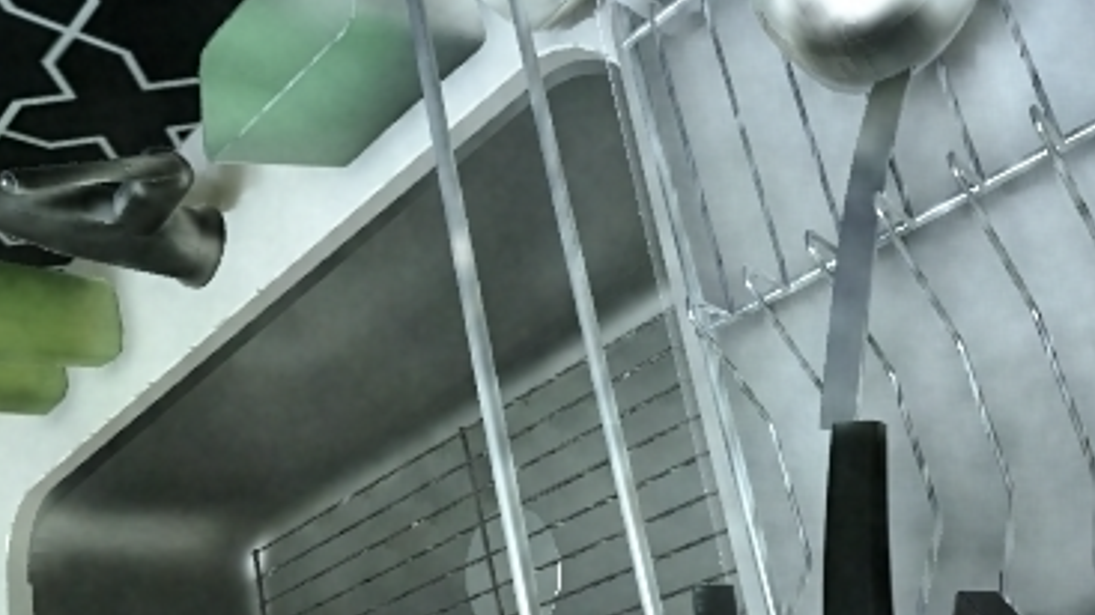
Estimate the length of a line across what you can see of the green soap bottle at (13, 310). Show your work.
Physical span: about 7.3 cm
Edge pixels: (7, 363), (20, 262)
Span in the image = sqrt((20 - 7)^2 + (363 - 262)^2) = 102 px
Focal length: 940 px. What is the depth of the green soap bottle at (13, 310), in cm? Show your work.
Depth = focal length * physical span / span in the image = 940 * 7.3 / 102 = 67.3 cm
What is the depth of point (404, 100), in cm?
50.9
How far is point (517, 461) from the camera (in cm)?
76.8
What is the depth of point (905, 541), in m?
0.33
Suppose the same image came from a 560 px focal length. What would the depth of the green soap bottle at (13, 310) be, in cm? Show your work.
Depth = focal length * physical span / span in the image = 560 * 7.3 / 102 = 40.1 cm
